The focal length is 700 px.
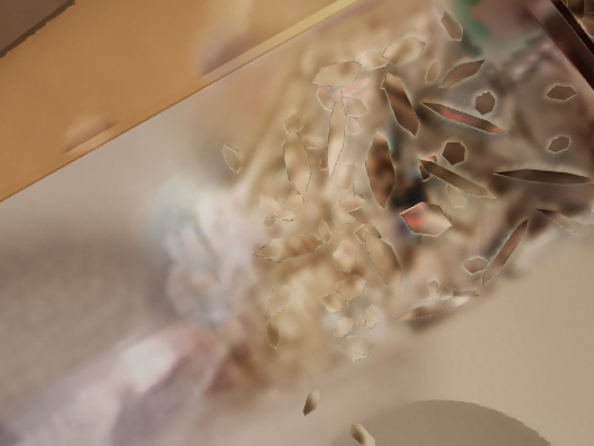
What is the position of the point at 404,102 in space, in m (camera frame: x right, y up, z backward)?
(0.049, 0.056, -0.323)

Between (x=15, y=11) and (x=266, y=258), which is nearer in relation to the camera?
(x=15, y=11)

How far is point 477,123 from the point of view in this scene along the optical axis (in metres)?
0.320

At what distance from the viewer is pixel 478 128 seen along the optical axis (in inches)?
12.61

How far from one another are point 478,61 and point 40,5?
7.57 inches

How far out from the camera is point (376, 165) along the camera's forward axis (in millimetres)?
324

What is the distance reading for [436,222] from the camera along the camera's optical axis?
0.321 meters

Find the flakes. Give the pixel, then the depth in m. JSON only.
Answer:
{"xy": [293, 159], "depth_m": 0.328}

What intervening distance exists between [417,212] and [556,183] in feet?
0.213

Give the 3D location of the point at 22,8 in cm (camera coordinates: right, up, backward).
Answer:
(-11.2, 8.8, -29.4)

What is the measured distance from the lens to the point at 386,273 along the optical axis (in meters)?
0.324

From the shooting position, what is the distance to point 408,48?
0.323 metres

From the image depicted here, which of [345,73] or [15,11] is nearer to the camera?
[15,11]

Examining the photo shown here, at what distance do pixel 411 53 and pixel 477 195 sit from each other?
72 millimetres

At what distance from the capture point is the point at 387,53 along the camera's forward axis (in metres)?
0.324

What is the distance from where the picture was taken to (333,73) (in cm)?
32.6

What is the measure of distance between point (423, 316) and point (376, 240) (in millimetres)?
41
